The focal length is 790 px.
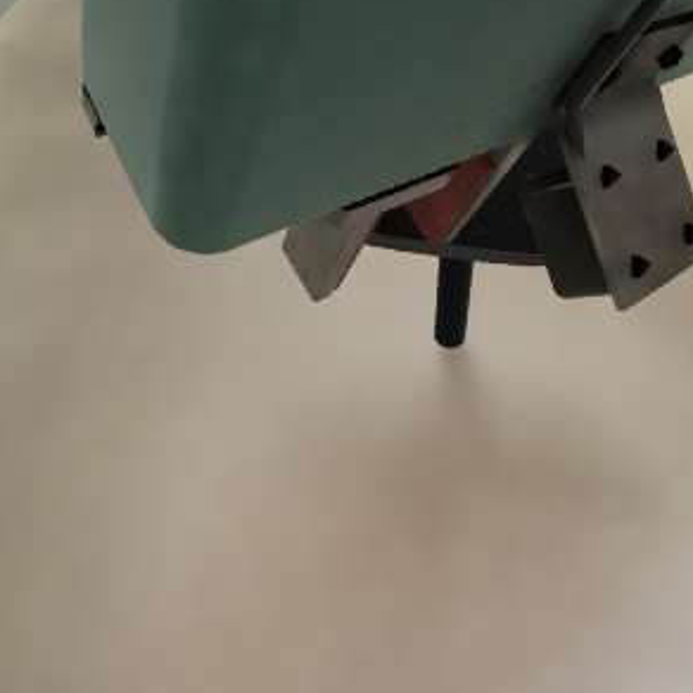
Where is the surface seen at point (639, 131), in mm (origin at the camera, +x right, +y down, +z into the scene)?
(51, -37, 126)

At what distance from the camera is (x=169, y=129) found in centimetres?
8.3

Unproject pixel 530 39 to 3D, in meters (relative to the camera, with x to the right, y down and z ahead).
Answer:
(0.023, -0.039, 0.094)

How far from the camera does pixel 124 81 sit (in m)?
0.091

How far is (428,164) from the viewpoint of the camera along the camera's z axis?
0.118m

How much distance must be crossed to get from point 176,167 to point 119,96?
0.016 meters

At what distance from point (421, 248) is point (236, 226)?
0.668 metres

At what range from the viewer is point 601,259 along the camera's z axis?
0.123 metres

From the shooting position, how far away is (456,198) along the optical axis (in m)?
0.197

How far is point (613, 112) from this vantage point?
12.3cm

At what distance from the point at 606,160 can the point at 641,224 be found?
0.013 metres

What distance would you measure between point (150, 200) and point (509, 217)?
65.6 cm

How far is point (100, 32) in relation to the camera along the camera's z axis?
9.3cm

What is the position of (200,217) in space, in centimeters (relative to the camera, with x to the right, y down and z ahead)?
(-1.8, -1.6, 9.6)

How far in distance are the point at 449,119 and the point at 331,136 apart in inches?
0.90

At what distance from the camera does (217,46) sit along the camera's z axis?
0.223ft

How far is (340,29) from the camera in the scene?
2.76 inches
